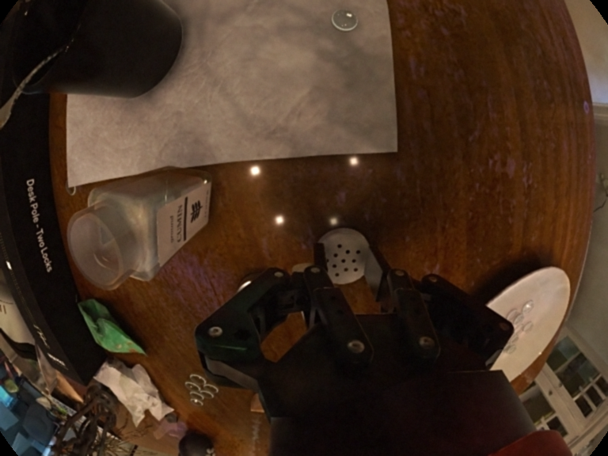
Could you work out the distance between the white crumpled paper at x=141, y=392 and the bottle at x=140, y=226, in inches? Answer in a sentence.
The segment joining the white crumpled paper at x=141, y=392 and the bottle at x=140, y=226 has a length of 12.3 in.
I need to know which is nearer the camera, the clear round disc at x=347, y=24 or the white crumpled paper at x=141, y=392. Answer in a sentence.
Between the clear round disc at x=347, y=24 and the white crumpled paper at x=141, y=392, the lens is nearest to the clear round disc.
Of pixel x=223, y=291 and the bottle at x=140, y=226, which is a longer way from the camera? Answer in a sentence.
When pixel x=223, y=291 and the bottle at x=140, y=226 are compared by camera distance, the farther is pixel x=223, y=291.
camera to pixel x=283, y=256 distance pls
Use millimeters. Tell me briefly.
The camera is separated from pixel x=283, y=256 by 193 mm.
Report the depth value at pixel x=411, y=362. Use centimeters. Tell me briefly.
Pixel x=411, y=362 lies at roughly 7.2 cm from the camera.
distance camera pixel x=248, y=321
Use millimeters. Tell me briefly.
Measured from the camera, pixel x=248, y=321 is 86 mm away.
